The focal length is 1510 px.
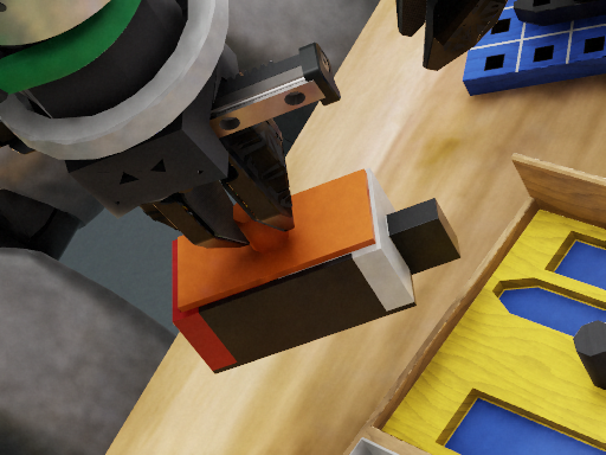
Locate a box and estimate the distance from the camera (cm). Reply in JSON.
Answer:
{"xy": [556, 184], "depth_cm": 52.5}

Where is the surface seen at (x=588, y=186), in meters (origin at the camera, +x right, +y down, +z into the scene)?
(0.097, -0.014, 0.512)

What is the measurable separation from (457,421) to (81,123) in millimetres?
181

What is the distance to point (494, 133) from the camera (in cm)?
63.4

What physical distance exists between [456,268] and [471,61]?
4.18 inches

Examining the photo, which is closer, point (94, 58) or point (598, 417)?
point (94, 58)

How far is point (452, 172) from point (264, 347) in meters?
0.150

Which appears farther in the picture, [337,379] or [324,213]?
[337,379]

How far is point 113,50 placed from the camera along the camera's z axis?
38.6cm

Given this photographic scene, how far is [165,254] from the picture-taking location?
1.718 metres

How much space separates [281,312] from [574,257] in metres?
0.108

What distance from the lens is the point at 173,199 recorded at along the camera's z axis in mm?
456

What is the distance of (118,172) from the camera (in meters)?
0.412

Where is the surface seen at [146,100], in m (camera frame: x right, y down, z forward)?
(-0.041, -0.033, 0.392)

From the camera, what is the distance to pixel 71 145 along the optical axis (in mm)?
397

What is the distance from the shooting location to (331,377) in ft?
1.925

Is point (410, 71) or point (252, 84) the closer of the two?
point (252, 84)

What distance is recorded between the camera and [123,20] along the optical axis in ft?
1.248
